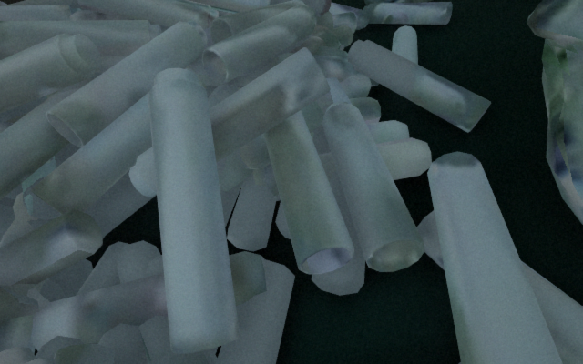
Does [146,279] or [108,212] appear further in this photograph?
[108,212]

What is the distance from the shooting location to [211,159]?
0.329 ft

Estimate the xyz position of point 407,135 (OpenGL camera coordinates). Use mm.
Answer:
(57, 23, -164)

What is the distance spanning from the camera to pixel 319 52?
0.707ft

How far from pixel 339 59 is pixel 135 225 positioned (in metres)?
0.150

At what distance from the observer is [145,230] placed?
0.558 feet

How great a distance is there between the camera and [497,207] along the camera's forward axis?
9.8 cm

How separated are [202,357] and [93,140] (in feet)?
0.297

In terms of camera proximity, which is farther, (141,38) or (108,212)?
(141,38)

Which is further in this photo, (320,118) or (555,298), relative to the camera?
(320,118)

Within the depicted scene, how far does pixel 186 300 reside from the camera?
8.5cm

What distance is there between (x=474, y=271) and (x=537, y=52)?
224 mm

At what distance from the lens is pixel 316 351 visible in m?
0.109

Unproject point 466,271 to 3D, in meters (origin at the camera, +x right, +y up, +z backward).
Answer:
(0.042, -0.022, -0.081)

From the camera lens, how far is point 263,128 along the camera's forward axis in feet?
0.402

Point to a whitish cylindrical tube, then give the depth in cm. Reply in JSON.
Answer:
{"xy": [313, 197], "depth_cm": 10.6}

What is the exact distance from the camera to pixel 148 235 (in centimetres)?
16.7

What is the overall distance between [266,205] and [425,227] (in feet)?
0.211
